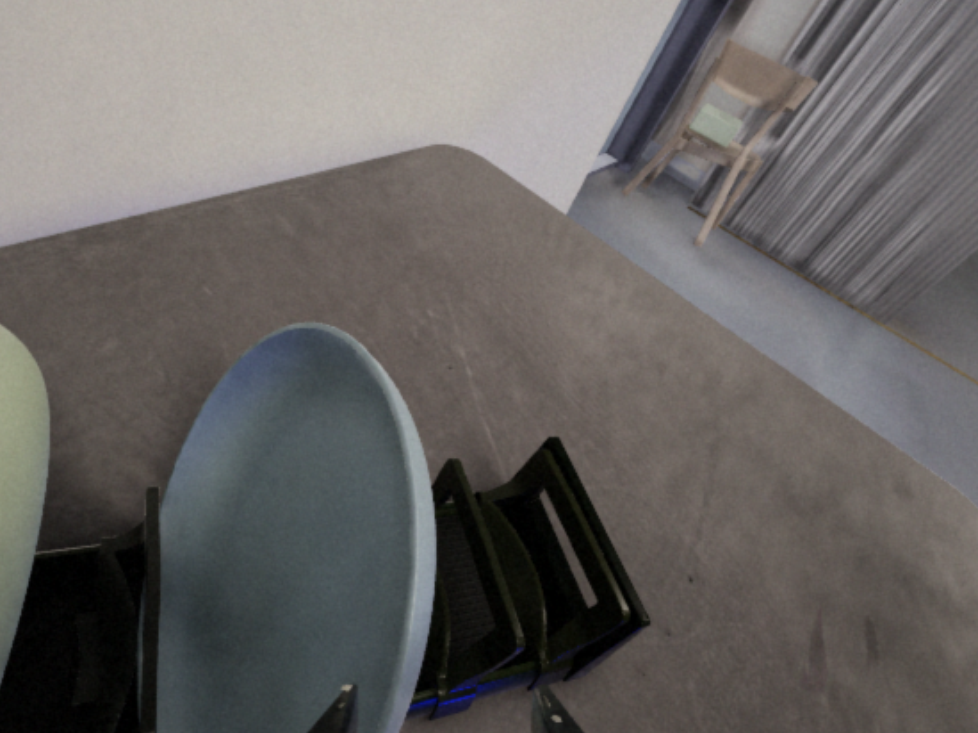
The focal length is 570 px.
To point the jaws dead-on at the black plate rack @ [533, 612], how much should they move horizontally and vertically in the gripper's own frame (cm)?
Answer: 5.2 right; 10.2 down
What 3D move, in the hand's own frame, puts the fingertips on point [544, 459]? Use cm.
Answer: 6.1 right; 2.0 down; 21.4 forward
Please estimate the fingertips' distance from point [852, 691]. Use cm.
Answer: 40.7
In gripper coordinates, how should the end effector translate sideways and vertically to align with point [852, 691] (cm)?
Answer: 27.8 right; 19.0 down
